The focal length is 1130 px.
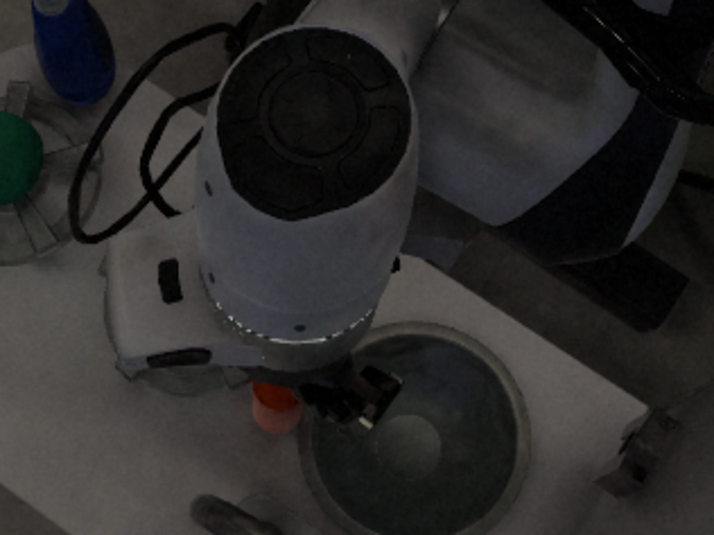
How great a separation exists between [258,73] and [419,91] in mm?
81

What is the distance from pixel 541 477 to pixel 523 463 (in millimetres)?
16

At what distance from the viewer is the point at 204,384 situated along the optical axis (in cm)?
78.8

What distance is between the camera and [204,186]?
41.1 cm

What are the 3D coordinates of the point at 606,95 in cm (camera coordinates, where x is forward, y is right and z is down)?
(41.7, 9.2, -6.4)

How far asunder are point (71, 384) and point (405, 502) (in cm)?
25.7

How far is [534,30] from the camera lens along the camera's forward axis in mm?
450

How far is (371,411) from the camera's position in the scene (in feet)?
2.01

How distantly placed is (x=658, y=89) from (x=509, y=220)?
0.11 metres

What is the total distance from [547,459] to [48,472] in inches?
13.70

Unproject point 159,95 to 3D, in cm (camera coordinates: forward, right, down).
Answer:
(86.1, -15.2, -13.2)

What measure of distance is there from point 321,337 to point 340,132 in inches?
5.16

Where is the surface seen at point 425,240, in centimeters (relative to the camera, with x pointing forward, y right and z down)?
(56.9, 3.5, -1.4)

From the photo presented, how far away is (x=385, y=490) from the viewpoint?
838mm

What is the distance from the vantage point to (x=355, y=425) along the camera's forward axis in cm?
62.7

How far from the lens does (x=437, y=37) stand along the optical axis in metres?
0.45

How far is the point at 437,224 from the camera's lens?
0.57 meters

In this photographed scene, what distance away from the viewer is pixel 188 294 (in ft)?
1.69
